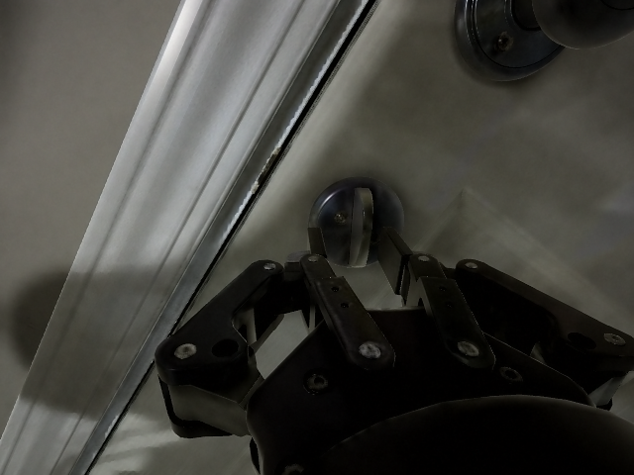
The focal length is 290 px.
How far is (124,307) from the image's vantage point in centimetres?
18.9

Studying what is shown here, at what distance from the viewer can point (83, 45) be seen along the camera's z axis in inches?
5.59

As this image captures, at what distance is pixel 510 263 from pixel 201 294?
0.757 feet

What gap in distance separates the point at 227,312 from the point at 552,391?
89mm

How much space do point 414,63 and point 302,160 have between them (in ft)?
0.264

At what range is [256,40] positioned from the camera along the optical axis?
0.136 m

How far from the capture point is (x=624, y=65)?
0.167 meters

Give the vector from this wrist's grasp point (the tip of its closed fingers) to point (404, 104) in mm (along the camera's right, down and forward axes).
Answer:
(31, -80, -6)

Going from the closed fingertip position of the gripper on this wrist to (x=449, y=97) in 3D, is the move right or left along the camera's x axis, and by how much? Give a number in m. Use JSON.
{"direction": "right", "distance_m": 0.057}

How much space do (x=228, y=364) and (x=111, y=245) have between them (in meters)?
0.138

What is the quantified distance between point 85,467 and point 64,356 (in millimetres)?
156

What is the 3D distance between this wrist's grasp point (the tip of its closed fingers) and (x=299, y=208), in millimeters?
41

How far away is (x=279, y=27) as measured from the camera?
0.135m

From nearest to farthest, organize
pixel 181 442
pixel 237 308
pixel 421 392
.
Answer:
pixel 421 392 < pixel 237 308 < pixel 181 442

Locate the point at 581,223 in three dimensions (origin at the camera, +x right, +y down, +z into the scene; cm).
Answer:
(18.4, -1.0, 20.4)

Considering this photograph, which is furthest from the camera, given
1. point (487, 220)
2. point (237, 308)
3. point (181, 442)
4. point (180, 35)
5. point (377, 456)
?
point (181, 442)

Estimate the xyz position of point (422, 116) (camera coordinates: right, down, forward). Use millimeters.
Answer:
(61, -71, 171)

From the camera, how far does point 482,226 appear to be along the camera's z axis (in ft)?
0.683

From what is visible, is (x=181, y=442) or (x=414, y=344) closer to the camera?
(x=414, y=344)

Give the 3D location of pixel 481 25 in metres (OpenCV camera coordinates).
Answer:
(0.082, -0.106, 0.147)

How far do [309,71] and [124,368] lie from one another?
0.233 m

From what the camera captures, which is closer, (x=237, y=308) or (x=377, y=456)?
(x=377, y=456)

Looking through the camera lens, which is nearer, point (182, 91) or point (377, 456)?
point (377, 456)

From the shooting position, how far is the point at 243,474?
0.303 metres

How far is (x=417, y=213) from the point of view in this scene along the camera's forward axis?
19.4 centimetres

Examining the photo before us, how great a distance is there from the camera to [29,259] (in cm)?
18.3

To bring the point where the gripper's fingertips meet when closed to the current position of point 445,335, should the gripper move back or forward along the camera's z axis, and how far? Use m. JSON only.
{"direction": "back", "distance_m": 0.094}
